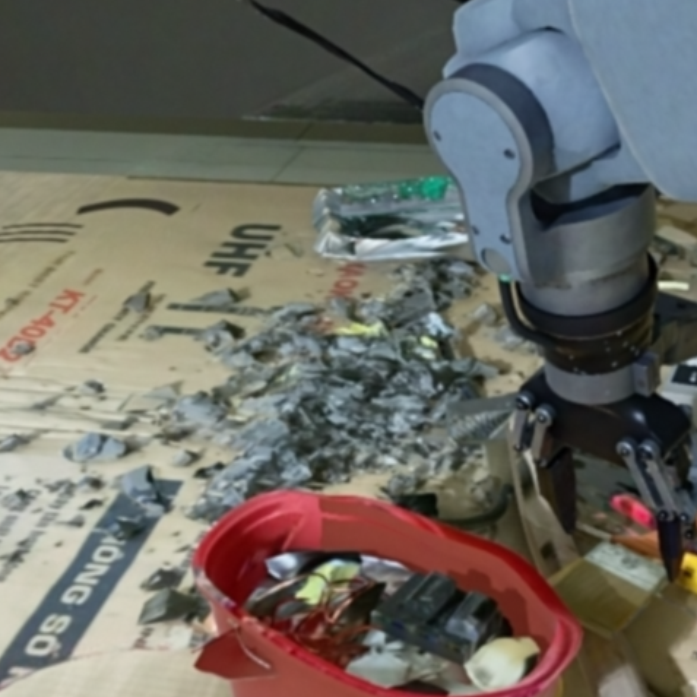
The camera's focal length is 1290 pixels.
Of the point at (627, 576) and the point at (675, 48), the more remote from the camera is the point at (627, 576).
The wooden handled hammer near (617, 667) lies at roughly 67.2cm from the camera.
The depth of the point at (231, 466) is 89.3cm.
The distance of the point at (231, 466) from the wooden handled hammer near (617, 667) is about 32.4cm.
